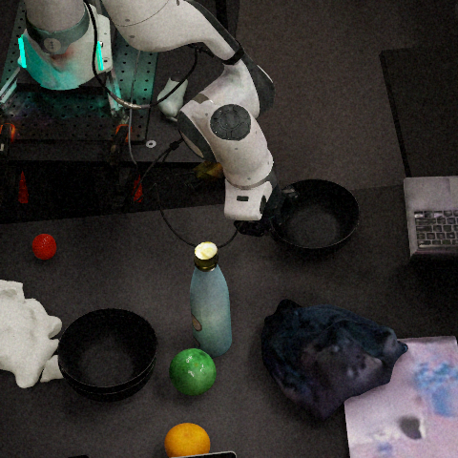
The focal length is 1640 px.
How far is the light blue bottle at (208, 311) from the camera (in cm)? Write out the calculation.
Actual size ≈ 6.7 cm
Edges: (191, 313), (229, 310)
Size in pixels = √((229 - 191)² + (313 - 310)²) = 38 px
Distance from the camera = focal length × actual size / size in pixels = 1640 × 6.7 / 38 = 289.2 cm
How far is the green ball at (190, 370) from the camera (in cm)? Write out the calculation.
Actual size ≈ 8.3 cm
Edges: (175, 355), (209, 389)
Size in pixels = √((209 - 175)² + (389 - 355)²) = 48 px
Distance from the camera = focal length × actual size / size in pixels = 1640 × 8.3 / 48 = 283.6 cm
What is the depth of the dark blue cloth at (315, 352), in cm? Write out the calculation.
Actual size ≈ 23.8 cm
Edges: (264, 323), (377, 387)
Size in pixels = √((377 - 264)² + (387 - 323)²) = 130 px
Distance from the camera = focal length × actual size / size in pixels = 1640 × 23.8 / 130 = 300.2 cm
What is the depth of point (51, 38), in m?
3.111
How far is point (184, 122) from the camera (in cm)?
282.3
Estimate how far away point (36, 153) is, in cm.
316.3
